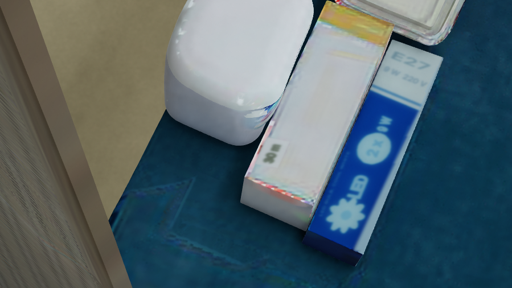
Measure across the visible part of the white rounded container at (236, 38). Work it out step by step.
Actual span ≈ 11.5 cm
Edge pixels: (174, 27), (290, 73)
Span in pixels = √((290 - 174)² + (73 - 27)²) = 125 px
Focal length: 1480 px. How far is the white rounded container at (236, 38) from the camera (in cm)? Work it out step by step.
Distance = focal length · actual span / span in pixels = 1480 · 11.5 / 125 = 136.2 cm
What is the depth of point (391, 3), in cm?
147.0
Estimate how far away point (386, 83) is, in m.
1.45
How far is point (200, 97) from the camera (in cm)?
135.9
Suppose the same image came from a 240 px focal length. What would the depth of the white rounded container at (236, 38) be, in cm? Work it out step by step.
Distance = focal length · actual span / span in pixels = 240 · 11.5 / 125 = 22.1 cm
